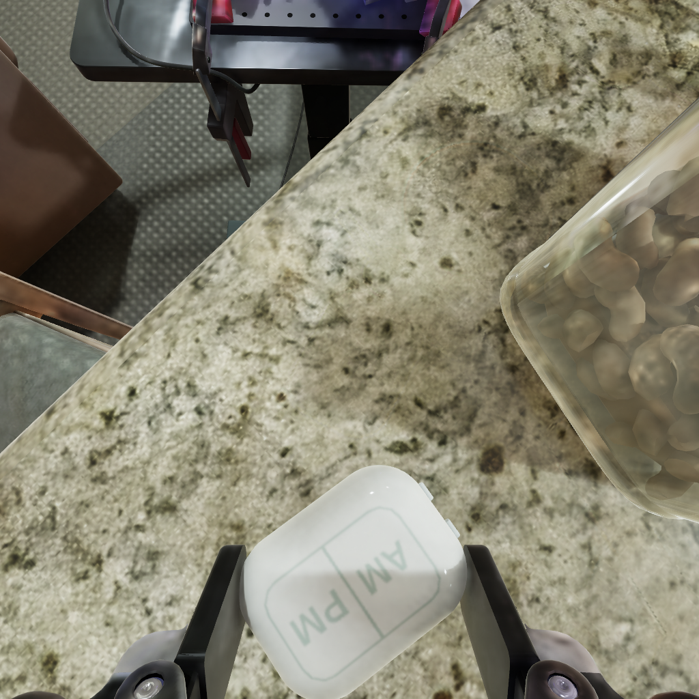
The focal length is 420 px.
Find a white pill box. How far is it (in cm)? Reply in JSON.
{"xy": [386, 591], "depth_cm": 10.8}
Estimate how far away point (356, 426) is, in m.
0.179
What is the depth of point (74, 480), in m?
0.177
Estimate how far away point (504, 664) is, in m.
0.088
